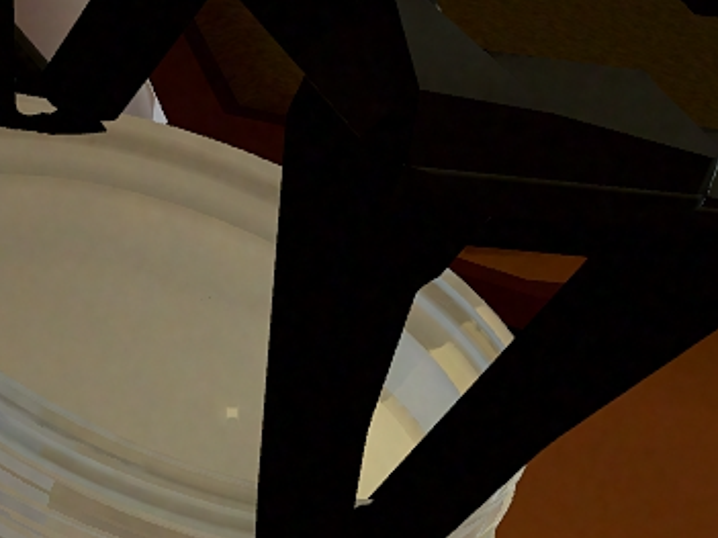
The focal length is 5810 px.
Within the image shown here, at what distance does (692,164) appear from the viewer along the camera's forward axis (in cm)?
65.7

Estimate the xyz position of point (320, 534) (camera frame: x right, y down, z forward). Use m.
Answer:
(-0.005, 0.031, 0.687)

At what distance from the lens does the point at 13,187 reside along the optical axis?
757 mm

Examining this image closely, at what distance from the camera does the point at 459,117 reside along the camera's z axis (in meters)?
0.637

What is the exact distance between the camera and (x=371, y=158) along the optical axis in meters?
0.638

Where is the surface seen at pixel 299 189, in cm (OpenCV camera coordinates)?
(-0.7, -0.9, 65.3)

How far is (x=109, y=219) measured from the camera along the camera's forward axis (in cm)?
76.6

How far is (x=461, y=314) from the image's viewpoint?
75.8cm

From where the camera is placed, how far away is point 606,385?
0.685 metres

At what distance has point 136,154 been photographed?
30.18 inches

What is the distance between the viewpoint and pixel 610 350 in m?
0.680
